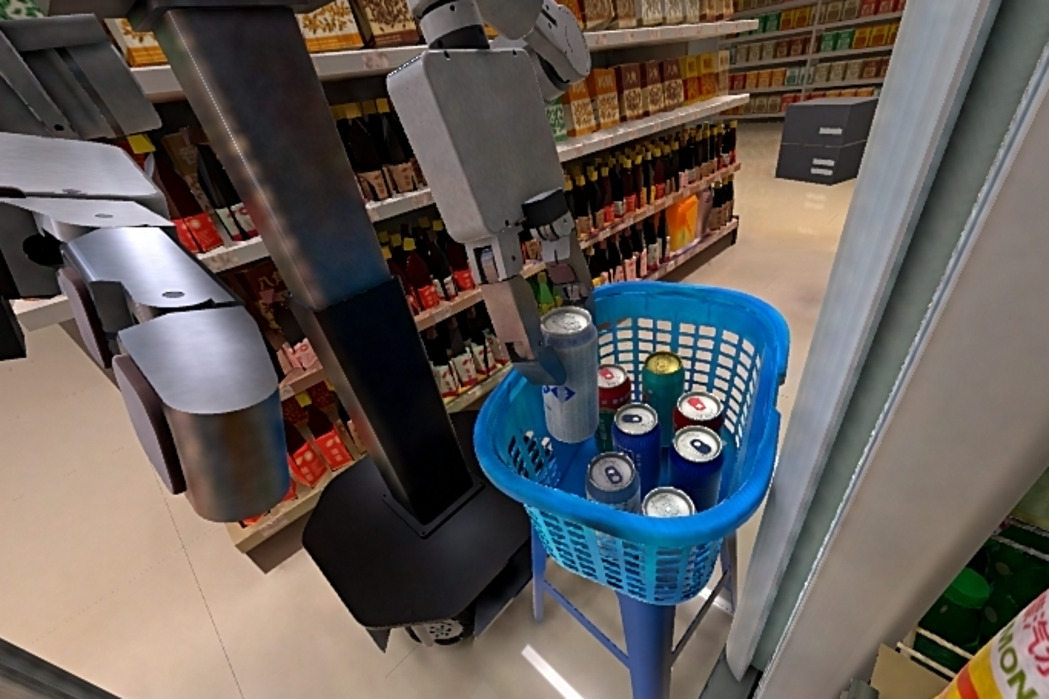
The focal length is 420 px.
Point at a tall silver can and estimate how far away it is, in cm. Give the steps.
Pixel: (581, 386)
Edges: (568, 307), (571, 442)
Apparent span = √((571 - 568)² + (442 - 307)²) = 135 px
True span ≈ 16.0 cm
Distance from the camera = focal length × true span / apparent span = 420 × 16.0 / 135 = 49.8 cm
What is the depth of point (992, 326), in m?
0.175
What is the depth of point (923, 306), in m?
0.240
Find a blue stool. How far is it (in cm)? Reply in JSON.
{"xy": [656, 662], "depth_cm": 66.6}
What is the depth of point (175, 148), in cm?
97.2
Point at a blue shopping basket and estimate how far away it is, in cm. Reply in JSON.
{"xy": [759, 441], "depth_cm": 40.4}
